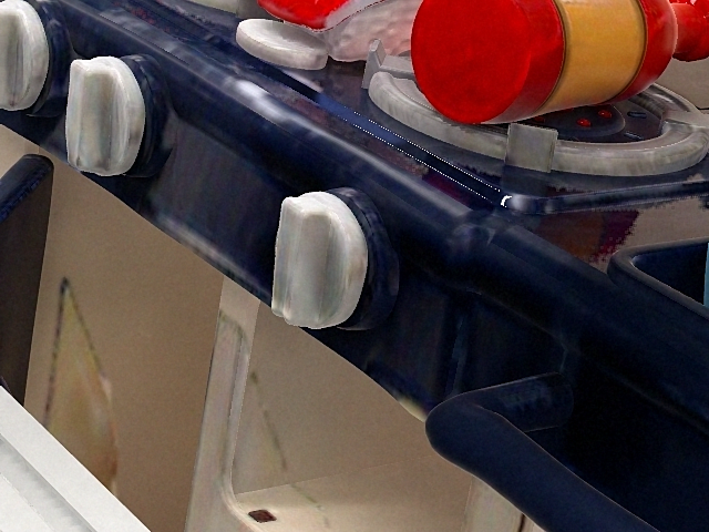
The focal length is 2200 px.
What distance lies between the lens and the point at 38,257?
0.586 metres

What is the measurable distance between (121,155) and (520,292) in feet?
0.424

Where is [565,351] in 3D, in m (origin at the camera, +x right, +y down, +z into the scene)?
(0.041, 0.017, 0.429)

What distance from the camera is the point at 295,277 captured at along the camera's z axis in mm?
459

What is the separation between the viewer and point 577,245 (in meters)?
0.440

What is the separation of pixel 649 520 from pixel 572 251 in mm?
57

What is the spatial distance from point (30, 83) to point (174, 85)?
0.167 ft

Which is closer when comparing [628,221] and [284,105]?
[628,221]

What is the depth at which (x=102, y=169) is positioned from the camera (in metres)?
0.529

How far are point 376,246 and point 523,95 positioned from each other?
47 mm

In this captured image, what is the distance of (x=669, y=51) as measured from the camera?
20.16 inches

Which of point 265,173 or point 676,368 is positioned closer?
point 676,368

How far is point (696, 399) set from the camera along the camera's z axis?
1.314 ft

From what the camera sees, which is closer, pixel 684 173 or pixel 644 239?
pixel 644 239

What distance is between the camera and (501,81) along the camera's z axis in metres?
0.470

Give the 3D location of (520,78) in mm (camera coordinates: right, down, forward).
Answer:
(35, -40, 467)

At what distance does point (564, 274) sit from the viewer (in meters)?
0.429
